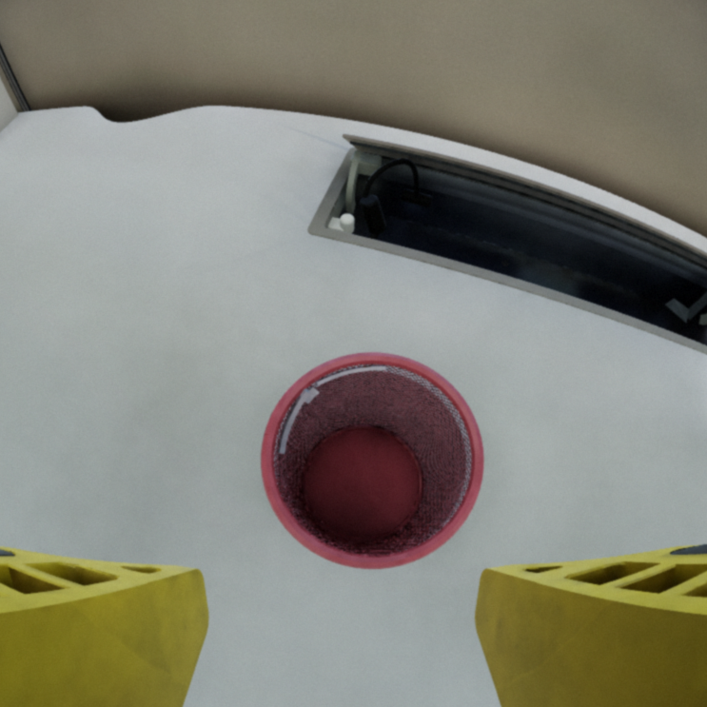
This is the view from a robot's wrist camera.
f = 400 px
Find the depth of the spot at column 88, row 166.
38.4 centimeters

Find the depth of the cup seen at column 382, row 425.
25.3 centimeters

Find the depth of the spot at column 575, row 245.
42.7 centimeters

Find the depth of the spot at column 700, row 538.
21.8 centimeters

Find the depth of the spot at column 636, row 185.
37.7 centimeters

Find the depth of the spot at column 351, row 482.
24.4 centimeters

